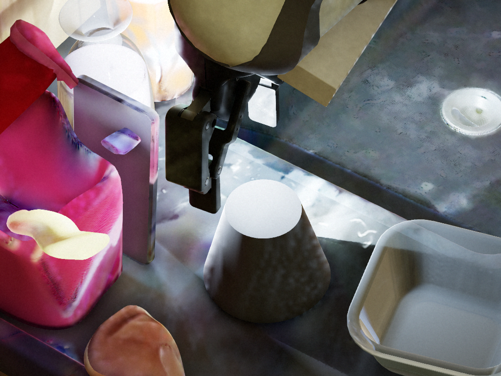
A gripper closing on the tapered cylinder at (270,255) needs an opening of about 0.09 m.
